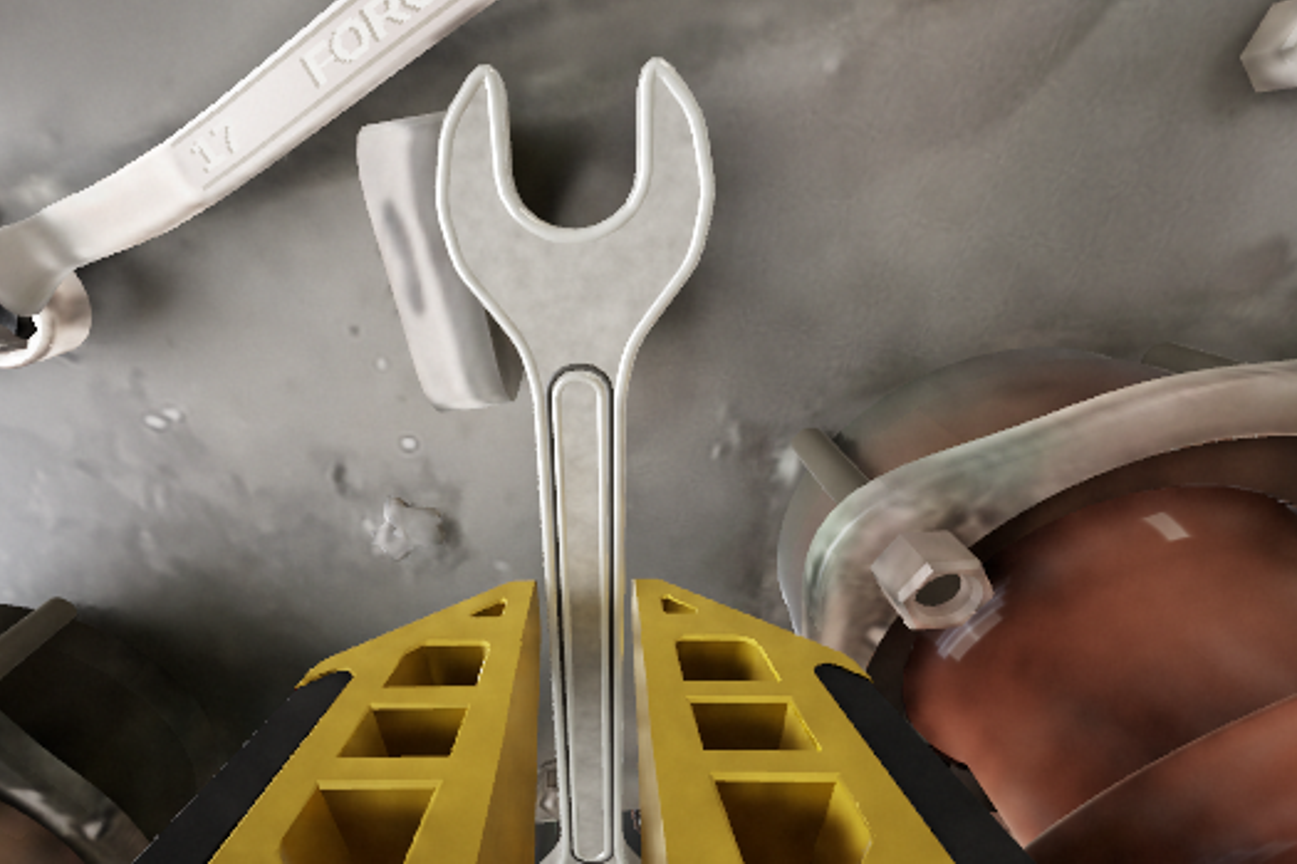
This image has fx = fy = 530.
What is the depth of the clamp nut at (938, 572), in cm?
8.9
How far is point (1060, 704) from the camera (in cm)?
9.0
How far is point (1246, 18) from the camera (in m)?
0.104
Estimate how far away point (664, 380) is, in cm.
13.3
